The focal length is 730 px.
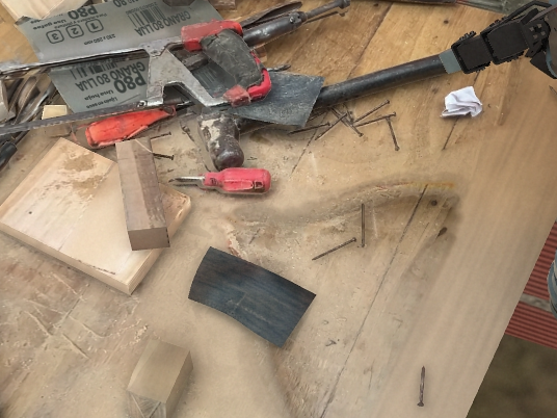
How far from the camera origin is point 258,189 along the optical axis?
0.756m

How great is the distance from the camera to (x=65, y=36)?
87.1 centimetres

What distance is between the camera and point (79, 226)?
72.0 centimetres

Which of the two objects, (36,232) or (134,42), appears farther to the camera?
(134,42)

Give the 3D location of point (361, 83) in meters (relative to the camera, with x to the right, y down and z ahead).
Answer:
(0.091, -0.139, 0.835)

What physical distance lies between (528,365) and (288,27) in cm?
91.1

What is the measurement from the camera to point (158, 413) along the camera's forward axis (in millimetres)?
599

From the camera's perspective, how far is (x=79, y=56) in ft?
2.738

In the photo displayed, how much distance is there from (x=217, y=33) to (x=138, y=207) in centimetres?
25.1

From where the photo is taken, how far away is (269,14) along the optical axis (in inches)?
35.66

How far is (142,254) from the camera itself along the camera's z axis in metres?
0.698

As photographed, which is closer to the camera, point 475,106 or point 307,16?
point 475,106

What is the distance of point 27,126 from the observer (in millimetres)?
785

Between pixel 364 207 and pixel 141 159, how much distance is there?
23.0 cm

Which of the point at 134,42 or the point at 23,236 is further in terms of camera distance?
the point at 134,42

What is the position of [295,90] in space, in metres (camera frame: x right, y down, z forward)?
(0.018, -0.130, 0.822)

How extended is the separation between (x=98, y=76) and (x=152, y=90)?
81 millimetres
